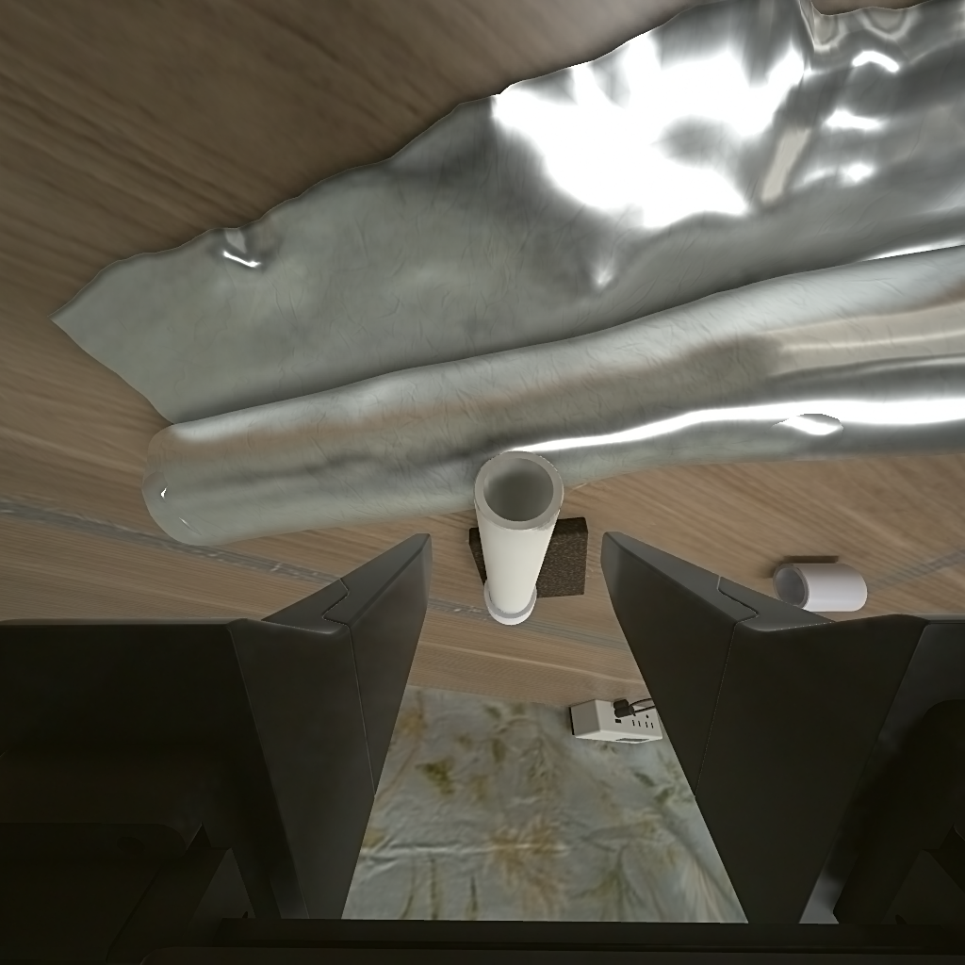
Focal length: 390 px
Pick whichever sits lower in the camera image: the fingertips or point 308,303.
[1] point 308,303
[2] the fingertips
[2] the fingertips
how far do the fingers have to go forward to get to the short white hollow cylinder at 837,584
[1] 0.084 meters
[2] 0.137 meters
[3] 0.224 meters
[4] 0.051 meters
[2] 0.137 meters
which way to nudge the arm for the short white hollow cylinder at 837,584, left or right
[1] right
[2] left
[1] right
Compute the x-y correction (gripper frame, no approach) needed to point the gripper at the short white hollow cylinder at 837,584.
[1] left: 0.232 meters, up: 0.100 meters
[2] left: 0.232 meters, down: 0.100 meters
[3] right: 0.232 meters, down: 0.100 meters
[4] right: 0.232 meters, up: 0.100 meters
[3] right: 0.232 meters, down: 0.100 meters
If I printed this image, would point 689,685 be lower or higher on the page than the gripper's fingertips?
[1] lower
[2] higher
[1] lower
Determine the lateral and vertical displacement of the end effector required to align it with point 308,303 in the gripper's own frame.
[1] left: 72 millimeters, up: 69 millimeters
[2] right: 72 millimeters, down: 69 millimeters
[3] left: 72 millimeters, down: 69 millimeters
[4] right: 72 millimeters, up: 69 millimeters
[1] left: 72 millimeters, up: 69 millimeters
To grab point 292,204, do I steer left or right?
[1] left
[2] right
[1] left
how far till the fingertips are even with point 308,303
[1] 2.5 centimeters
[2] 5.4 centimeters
[2] 5.4 centimeters
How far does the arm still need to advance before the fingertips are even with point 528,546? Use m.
0.010 meters
